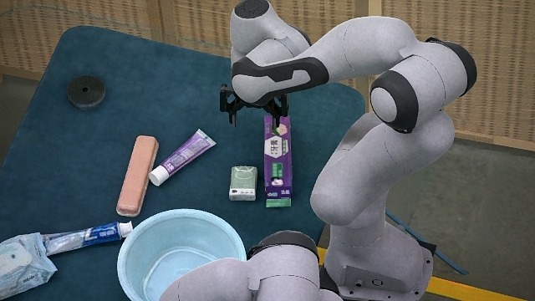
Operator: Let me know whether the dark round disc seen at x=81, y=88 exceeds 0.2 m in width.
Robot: No.
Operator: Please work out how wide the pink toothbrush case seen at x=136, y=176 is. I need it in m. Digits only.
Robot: 0.05
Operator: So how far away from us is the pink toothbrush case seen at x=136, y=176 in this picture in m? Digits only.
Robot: 4.62
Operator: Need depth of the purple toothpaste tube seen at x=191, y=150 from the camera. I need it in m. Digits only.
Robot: 4.66
